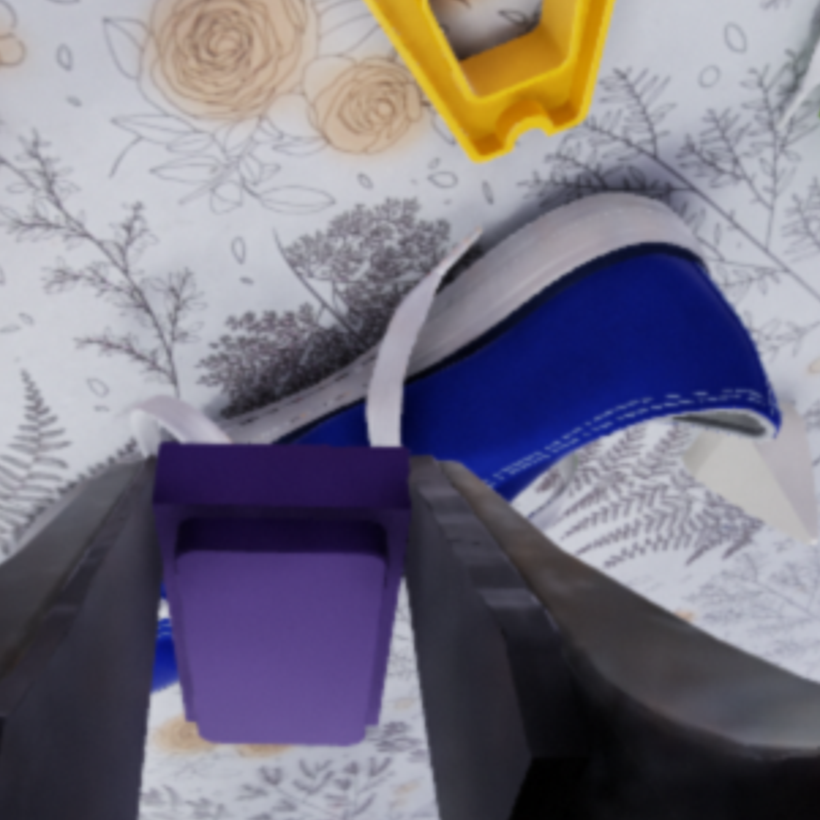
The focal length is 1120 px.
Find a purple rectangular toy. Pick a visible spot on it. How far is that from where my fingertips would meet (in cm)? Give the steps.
Where the fingertips would meet: pixel (280, 450), depth ≈ 14.3 cm
Purple rectangular toy: pixel (314, 663), depth ≈ 15.8 cm
Forward = object depth - fingertip depth = 15.8 - 14.3 = 1.5 cm
Right of the fingertips ≈ 0.5 cm
Down from the fingertips ≈ 3.1 cm
Total distance = √(forward² + right² + down²) = √(1.5² + 0.5² + 3.1²) = 3.5 cm
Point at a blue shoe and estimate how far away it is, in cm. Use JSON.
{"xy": [573, 355], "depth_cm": 29.1}
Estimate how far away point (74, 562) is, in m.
0.106
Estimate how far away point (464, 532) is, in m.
0.114
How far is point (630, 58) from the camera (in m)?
0.285
